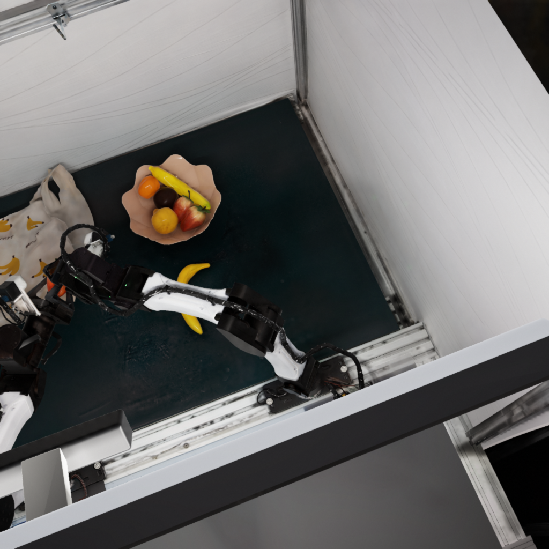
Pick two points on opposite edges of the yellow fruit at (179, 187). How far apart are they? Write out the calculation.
True span ~ 18.3 cm
Edge pixels: (149, 166), (210, 208)
Span in pixels = sqrt((210 - 149)**2 + (208 - 166)**2) = 74 px
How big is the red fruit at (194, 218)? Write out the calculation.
True span ~ 7.4 cm
Edge pixels: (186, 231), (202, 206)
Span in pixels = sqrt((202 - 186)**2 + (231 - 206)**2) = 30 px
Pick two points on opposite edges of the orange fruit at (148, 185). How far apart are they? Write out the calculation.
True span ~ 6.0 cm
Edge pixels: (140, 196), (155, 178)
Span in pixels = sqrt((155 - 140)**2 + (196 - 178)**2) = 23 px
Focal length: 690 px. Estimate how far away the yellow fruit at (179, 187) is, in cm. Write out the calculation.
Depth = focal length * true span / span in pixels = 690 * 18.3 / 74 = 170.6 cm
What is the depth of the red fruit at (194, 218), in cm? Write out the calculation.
Depth = focal length * true span / span in pixels = 690 * 7.4 / 30 = 170.2 cm
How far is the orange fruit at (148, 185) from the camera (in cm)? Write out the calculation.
Depth = focal length * true span / span in pixels = 690 * 6.0 / 23 = 180.0 cm
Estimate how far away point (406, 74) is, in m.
1.152
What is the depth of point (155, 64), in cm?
162.7
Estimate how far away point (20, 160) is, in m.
1.763
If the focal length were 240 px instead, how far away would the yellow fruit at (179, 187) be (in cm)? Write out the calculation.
Depth = focal length * true span / span in pixels = 240 * 18.3 / 74 = 59.4 cm
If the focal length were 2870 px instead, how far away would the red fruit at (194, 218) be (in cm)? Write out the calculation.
Depth = focal length * true span / span in pixels = 2870 * 7.4 / 30 = 707.9 cm
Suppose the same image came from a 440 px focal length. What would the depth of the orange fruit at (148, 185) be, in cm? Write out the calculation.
Depth = focal length * true span / span in pixels = 440 * 6.0 / 23 = 114.8 cm
